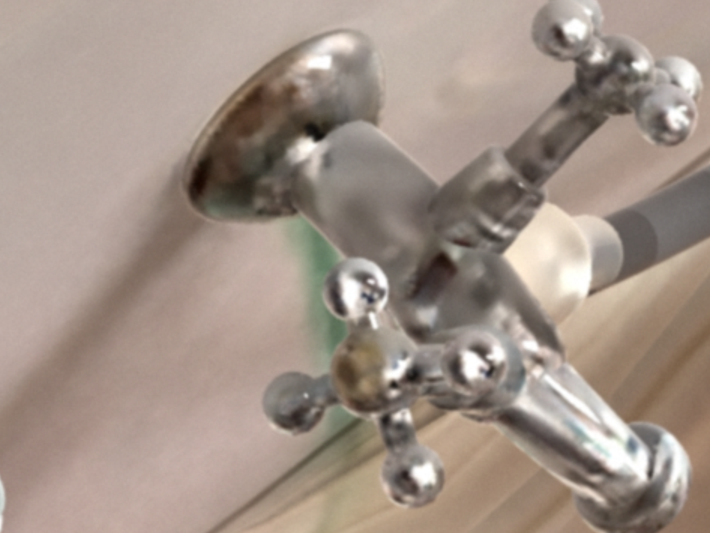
Give an estimate of the distance between point (x=517, y=168) and the chrome tap located at (x=308, y=116). (in millimetres) Answer: I get 48 millimeters.
How far into the scene is the chrome tap located at (x=308, y=116), counting from the camera? (in millimetres) Answer: Roughly 993 millimeters from the viewpoint.
Camera-to-point (x=517, y=168) range? (in millimetres) Answer: It's roughly 980 millimeters from the lens.
